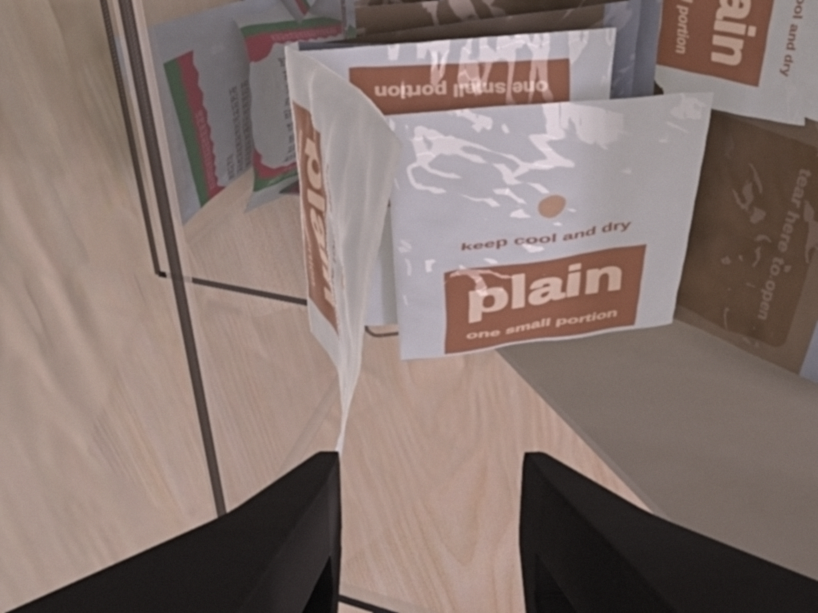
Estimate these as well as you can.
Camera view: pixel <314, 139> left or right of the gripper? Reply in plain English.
Looks like left.
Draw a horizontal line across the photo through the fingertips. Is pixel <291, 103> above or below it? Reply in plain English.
Pixel <291, 103> appears above the fingertips in the photo.
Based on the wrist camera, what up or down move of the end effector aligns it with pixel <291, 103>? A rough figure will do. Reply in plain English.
4 cm up relative to the gripper axis.
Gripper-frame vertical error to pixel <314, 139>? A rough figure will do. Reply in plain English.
Estimate: 3 cm up.
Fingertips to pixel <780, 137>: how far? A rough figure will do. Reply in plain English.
I estimate 14 cm.
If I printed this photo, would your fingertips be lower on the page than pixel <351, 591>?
No.
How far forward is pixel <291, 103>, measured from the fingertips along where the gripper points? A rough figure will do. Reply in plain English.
About 8 cm.
